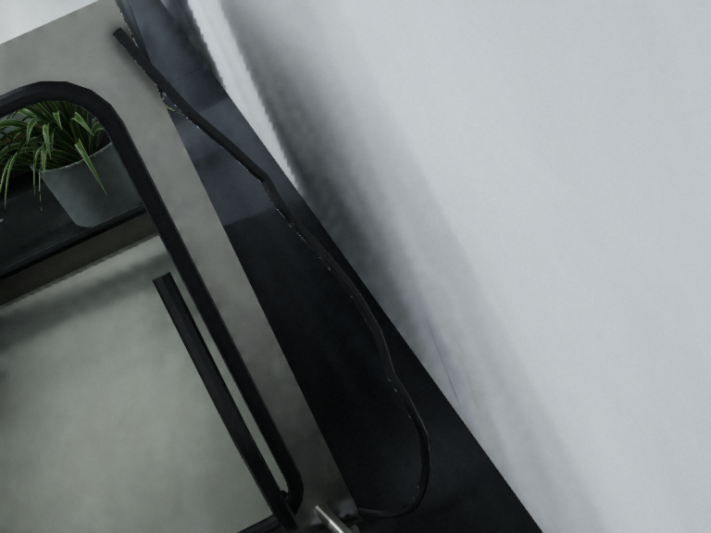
The spot at pixel <34, 49> is at a depth of 29.3 inches.
Relative to the camera, the spot at pixel <385, 501> sits at a depth of 41.8 inches.
The estimated distance from the spot at pixel <385, 501> to the spot at pixel <34, 49> is 21.2 inches.
In this photo, of the spot at pixel <575, 283> and the spot at pixel <388, 390>, the one closer to the camera is the spot at pixel <575, 283>.
The camera sees the spot at pixel <687, 155> at a depth of 13.9 inches.
